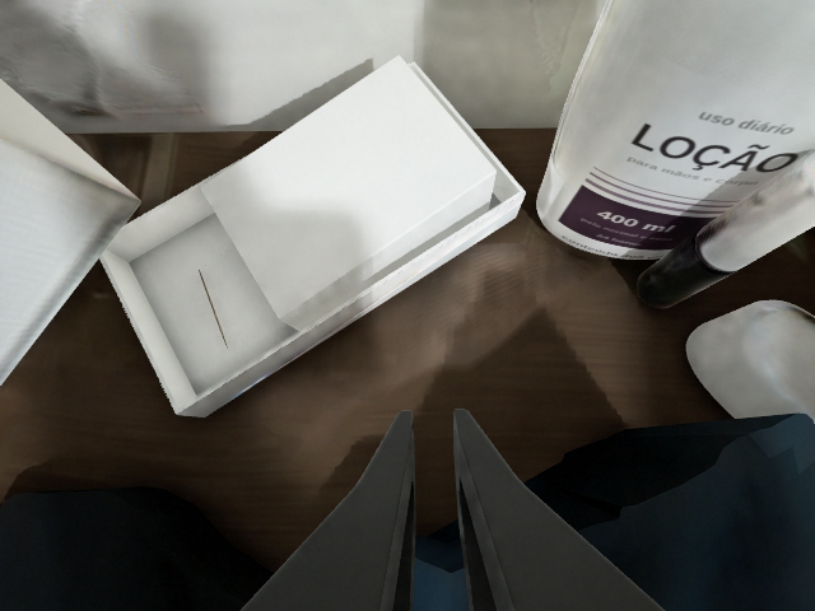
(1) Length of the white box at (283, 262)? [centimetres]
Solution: 16.5cm
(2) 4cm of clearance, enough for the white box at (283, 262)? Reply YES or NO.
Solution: NO
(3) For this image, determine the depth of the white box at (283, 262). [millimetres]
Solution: 182mm
